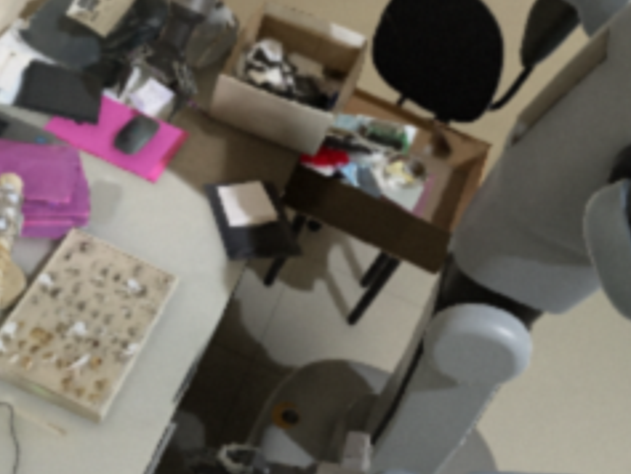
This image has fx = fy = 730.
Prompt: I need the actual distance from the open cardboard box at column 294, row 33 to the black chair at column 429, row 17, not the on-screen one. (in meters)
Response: 0.72 m

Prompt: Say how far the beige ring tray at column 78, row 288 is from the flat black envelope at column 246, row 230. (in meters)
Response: 0.34 m

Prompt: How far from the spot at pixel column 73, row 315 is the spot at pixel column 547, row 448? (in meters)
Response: 1.58 m

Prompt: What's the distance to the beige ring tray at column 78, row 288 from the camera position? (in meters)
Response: 1.05 m

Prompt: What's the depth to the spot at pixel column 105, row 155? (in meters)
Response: 1.29 m

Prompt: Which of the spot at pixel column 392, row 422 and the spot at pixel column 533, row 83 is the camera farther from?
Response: the spot at pixel column 533, row 83

